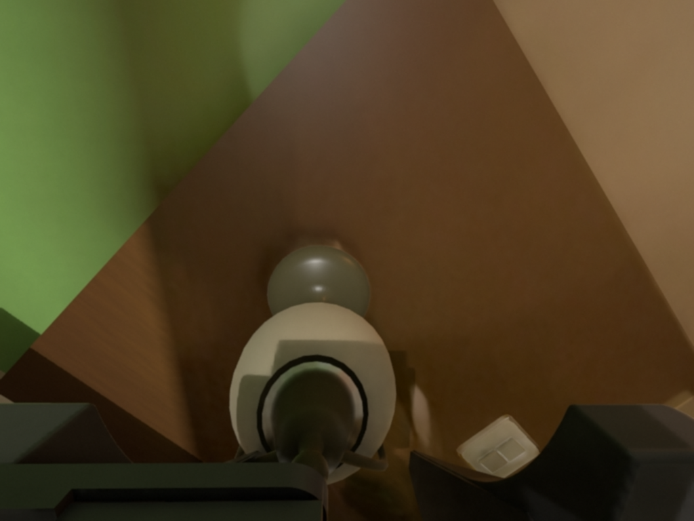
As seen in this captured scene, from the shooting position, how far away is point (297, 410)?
103 mm

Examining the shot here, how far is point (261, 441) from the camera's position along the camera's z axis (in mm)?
127

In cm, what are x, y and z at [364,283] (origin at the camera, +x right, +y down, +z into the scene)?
(1.8, 2.3, 27.6)

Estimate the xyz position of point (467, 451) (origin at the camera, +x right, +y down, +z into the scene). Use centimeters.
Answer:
(15.7, 24.9, 35.5)

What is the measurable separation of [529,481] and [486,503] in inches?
0.85

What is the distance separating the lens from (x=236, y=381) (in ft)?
0.508

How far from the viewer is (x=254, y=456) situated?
12.2 centimetres

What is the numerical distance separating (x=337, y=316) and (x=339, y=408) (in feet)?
0.215

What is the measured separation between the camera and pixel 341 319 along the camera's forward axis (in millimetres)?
169

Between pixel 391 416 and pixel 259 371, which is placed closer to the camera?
pixel 259 371

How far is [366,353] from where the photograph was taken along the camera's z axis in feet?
0.500

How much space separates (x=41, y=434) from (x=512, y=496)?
0.090 m

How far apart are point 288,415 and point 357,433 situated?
45 millimetres

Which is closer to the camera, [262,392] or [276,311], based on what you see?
[262,392]

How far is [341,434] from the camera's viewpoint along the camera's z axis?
0.336 feet

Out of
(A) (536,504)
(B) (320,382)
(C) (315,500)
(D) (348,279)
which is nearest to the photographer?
(C) (315,500)

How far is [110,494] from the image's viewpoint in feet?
0.104

